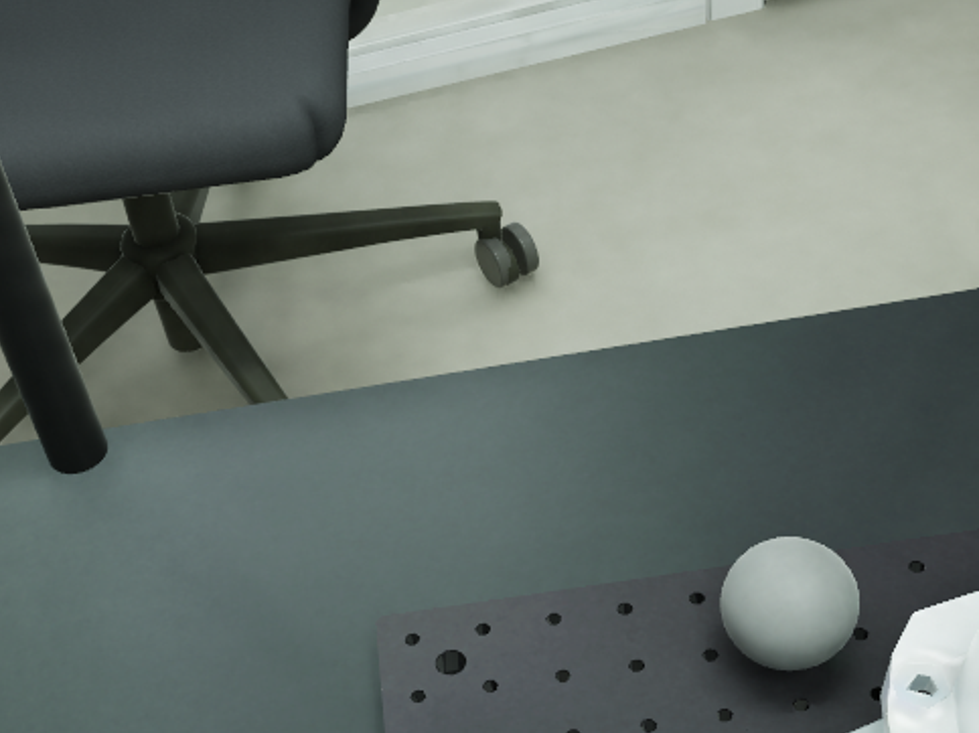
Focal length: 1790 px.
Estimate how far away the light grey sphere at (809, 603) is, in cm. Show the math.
Physical size ≈ 4.4 cm
Edges: (719, 603), (859, 603)
Size in the image = 859 - 719 = 140 px
Depth = focal length · physical size / size in the image = 1790 · 4.4 / 140 = 56.3 cm
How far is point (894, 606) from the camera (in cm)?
61.5
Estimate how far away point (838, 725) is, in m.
0.589
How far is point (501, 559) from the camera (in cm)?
67.4
